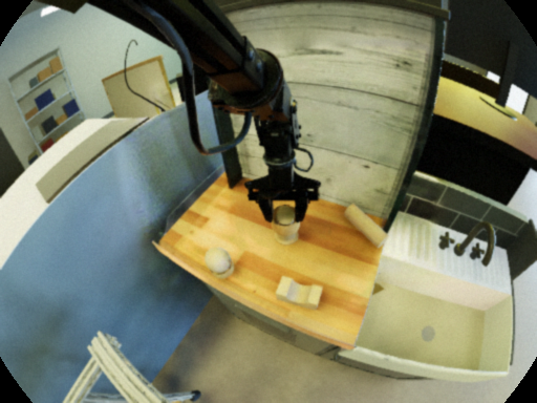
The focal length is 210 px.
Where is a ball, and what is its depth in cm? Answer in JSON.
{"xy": [217, 261], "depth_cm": 30.2}
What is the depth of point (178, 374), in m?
0.589
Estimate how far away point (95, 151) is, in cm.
34.4
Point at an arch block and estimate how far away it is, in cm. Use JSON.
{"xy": [287, 288], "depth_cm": 27.9}
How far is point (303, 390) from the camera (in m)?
0.534
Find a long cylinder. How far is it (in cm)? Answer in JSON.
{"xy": [367, 230], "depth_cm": 33.8}
